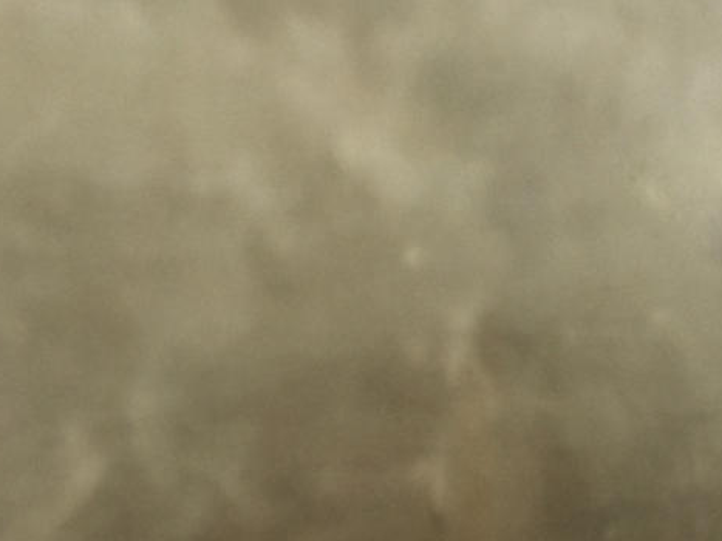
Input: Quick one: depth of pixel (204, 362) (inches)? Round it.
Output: 4 in.
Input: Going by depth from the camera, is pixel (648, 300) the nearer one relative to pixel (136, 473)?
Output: No.
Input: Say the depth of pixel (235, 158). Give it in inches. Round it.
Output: 4 in.
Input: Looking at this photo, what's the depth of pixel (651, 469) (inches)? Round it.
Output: 5 in.
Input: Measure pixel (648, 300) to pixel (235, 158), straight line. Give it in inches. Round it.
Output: 2 in.
